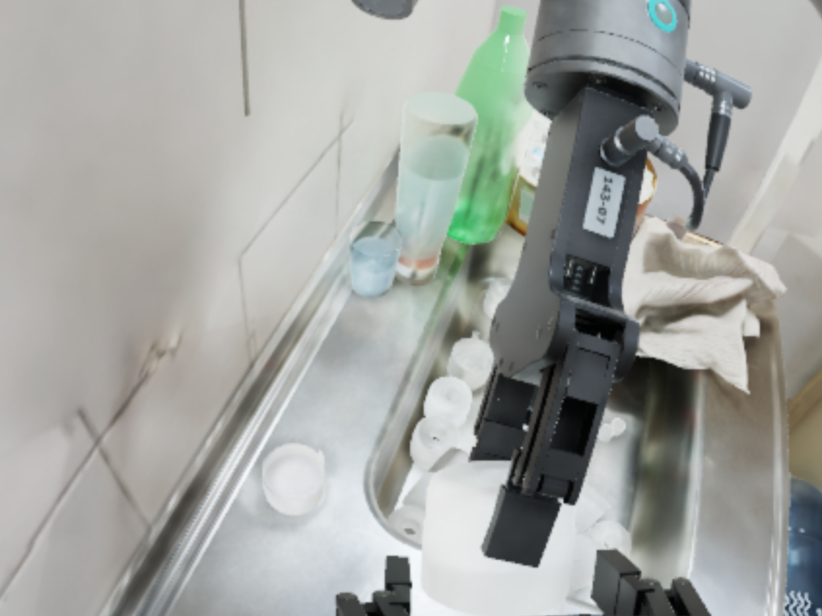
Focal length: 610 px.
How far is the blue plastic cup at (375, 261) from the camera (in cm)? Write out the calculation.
Actual size ≈ 8.4 cm
Endpoints: (375, 221), (375, 297)
Size in the image = 297 - 221 = 76 px
Distance = focal length * actual size / size in the image = 610 * 8.4 / 76 = 67.4 cm
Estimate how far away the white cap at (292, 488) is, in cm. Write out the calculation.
Actual size ≈ 6.2 cm
Endpoints: (292, 443), (292, 514)
Size in the image = 514 - 443 = 71 px
Distance = focal length * actual size / size in the image = 610 * 6.2 / 71 = 53.3 cm
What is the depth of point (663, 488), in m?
0.623
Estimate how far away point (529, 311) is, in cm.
18.1
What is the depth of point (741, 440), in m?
0.581
